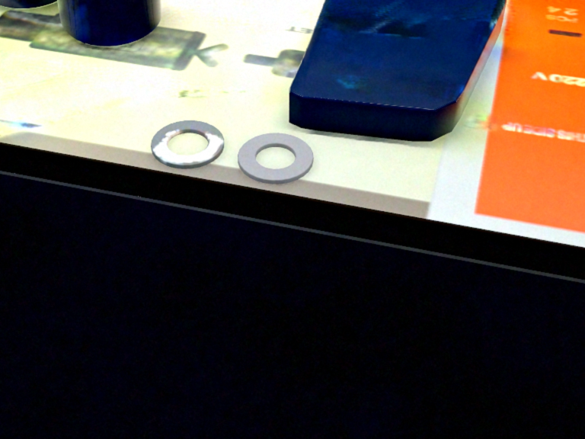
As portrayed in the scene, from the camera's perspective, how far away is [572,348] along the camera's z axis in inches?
59.88

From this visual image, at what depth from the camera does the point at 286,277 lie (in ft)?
5.353

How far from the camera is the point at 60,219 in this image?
1.736 metres

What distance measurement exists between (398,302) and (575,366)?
31.0cm

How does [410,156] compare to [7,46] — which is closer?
[410,156]

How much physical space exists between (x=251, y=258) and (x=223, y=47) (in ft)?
2.903

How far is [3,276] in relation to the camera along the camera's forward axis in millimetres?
1626

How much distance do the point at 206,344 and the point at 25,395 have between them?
30.2cm

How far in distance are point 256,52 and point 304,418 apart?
76.3 centimetres

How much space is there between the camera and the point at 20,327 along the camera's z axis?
5.049ft

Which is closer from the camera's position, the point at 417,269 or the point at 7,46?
the point at 7,46

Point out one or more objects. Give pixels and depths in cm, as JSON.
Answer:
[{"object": "grey ring", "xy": [243, 157], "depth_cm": 69.0}]

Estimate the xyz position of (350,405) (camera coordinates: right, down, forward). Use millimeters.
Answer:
(92, 295, 1430)

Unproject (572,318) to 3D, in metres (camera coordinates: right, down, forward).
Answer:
(0.484, 0.170, 1.570)

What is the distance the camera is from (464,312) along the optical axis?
1576mm

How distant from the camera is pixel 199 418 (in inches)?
55.50

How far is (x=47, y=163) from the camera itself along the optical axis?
0.706 meters

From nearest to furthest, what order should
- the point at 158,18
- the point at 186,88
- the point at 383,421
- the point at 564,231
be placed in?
the point at 564,231 → the point at 186,88 → the point at 158,18 → the point at 383,421
